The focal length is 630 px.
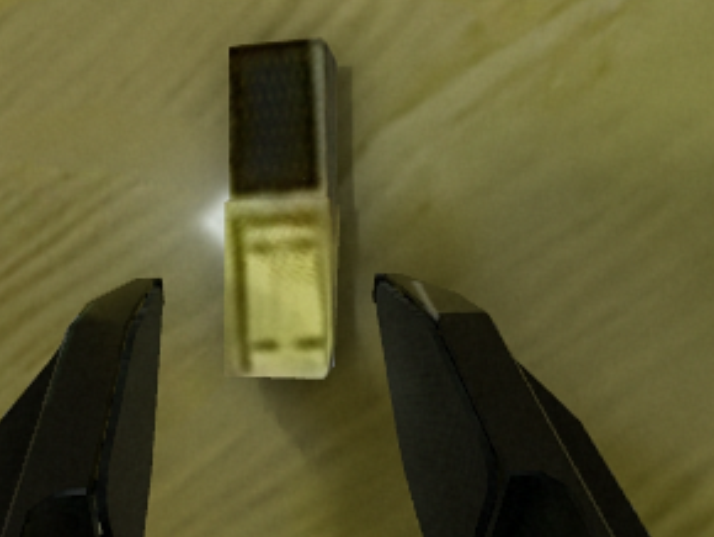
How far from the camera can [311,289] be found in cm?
12.5

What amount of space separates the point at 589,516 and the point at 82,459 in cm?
4.7

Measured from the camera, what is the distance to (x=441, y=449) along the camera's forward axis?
0.08 metres

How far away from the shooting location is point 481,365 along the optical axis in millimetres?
75

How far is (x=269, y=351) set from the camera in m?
0.12

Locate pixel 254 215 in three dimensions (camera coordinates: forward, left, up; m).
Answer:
(0.125, 0.022, 0.011)

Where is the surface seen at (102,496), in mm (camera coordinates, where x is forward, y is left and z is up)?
(57, 25, -22)

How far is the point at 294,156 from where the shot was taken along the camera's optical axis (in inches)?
4.94

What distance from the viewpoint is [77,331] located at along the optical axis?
7.3 cm

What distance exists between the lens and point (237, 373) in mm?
125

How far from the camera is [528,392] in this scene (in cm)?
7.2
